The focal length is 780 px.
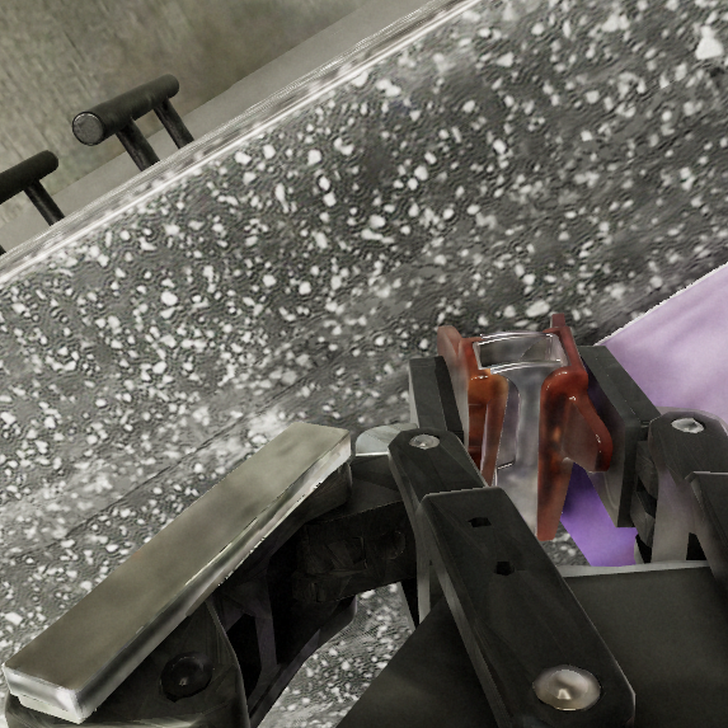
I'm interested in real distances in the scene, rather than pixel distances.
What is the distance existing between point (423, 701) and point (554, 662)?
1.4 cm

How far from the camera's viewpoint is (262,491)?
10.4 centimetres

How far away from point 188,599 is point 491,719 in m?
0.035

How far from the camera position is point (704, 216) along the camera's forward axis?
162 millimetres

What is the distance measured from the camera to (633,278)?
0.167 m

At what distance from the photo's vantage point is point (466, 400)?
14.9 cm

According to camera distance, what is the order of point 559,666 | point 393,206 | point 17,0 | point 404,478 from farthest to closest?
point 17,0 > point 393,206 > point 404,478 > point 559,666

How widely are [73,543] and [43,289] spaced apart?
65 mm

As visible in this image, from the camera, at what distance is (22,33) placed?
0.926m

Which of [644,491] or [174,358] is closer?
[644,491]

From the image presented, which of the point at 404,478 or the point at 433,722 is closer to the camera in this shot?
the point at 433,722

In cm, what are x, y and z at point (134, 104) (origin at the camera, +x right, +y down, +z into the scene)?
(-9.3, -10.4, 31.7)

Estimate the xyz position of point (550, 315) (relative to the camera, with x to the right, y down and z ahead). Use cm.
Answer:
(4.1, -1.0, 17.0)

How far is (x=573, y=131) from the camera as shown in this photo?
0.154 meters

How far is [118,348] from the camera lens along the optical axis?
169mm

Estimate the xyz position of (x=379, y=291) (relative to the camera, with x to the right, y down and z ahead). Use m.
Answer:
(0.003, -0.015, 0.166)

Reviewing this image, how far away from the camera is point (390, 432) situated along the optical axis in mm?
139

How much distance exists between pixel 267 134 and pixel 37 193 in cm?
28.4

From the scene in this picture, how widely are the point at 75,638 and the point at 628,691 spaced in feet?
0.175

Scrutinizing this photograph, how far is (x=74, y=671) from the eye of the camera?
2.94 inches

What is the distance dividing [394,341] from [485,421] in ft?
0.110

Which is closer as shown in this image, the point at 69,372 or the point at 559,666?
the point at 559,666

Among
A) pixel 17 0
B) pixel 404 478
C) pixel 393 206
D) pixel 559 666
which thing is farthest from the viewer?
pixel 17 0
